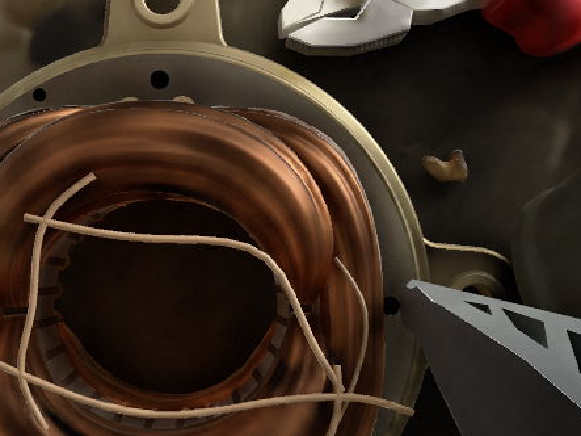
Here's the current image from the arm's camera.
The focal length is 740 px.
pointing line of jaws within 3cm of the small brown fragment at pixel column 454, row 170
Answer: nope
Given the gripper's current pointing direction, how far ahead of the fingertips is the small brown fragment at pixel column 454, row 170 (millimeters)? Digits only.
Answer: 64
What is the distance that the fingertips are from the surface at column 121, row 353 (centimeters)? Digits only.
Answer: 6.4
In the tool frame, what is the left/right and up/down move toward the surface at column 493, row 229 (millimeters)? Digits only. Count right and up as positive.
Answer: +79, -11
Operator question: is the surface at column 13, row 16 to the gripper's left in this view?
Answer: yep
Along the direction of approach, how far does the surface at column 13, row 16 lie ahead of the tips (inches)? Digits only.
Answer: 3.3
